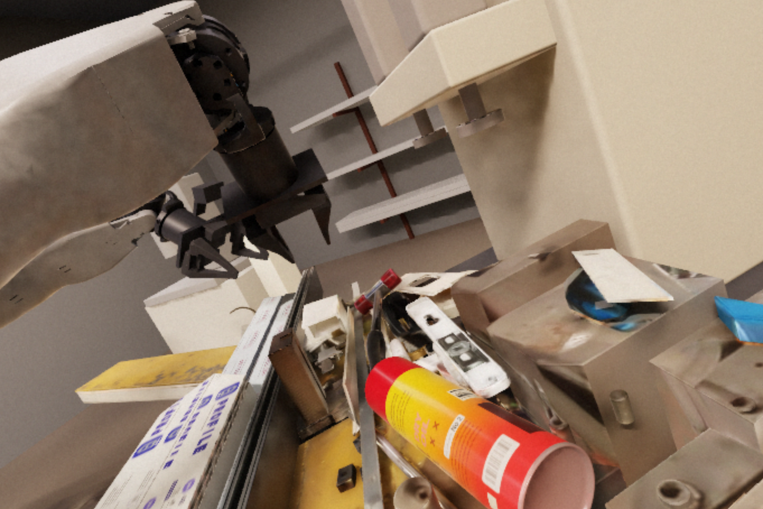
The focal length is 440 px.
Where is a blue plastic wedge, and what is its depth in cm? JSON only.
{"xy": [752, 323], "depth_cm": 28.2}
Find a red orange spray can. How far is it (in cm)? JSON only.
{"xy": [538, 493], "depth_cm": 27.6}
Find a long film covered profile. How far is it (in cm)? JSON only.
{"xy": [256, 340], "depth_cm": 82.8}
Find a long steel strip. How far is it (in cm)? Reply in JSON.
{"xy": [369, 456], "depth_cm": 39.5}
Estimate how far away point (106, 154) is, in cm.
26.4
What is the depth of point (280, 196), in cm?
41.6
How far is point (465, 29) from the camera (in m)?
0.37
